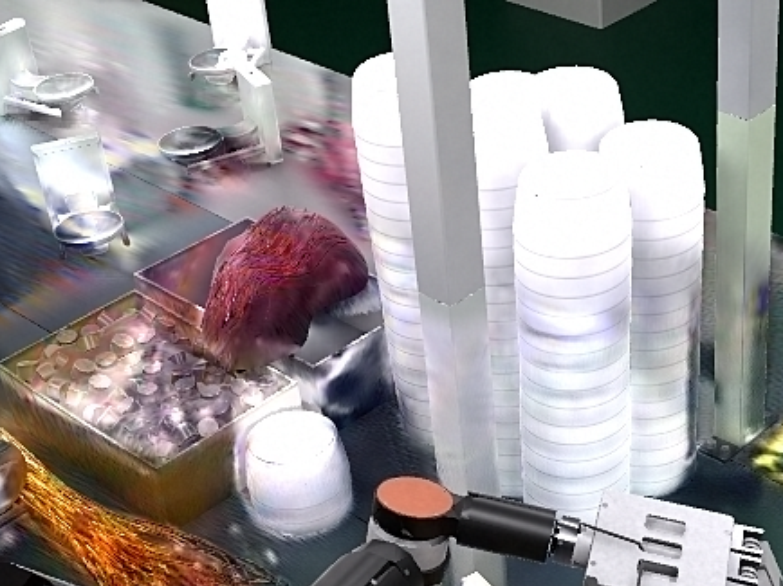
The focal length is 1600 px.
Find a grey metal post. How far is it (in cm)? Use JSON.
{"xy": [437, 224], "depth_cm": 131.8}
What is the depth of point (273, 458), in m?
1.735
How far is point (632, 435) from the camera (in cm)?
175.4
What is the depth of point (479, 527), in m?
1.321
